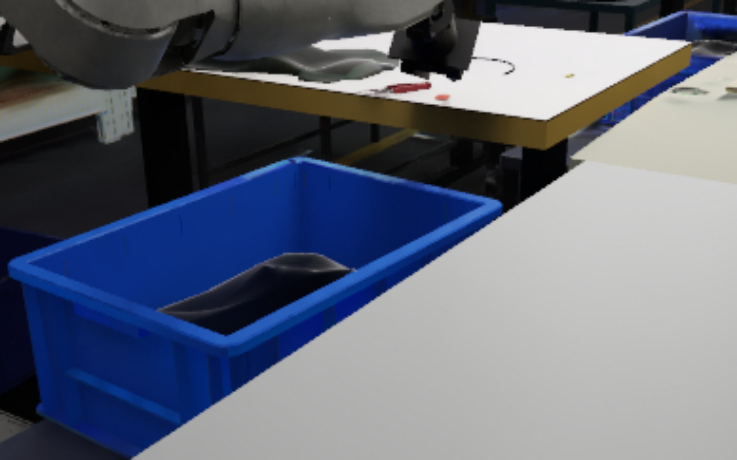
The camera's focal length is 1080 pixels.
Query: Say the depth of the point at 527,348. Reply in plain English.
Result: I'd estimate 0.822 m.
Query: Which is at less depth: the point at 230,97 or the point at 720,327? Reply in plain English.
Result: I'd say the point at 720,327.
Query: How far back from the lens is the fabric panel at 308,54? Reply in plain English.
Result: The depth is 1.656 m.
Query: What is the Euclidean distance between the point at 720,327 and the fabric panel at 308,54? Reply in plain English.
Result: I get 0.953 m.
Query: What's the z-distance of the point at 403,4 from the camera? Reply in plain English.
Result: 1.125 m or so.
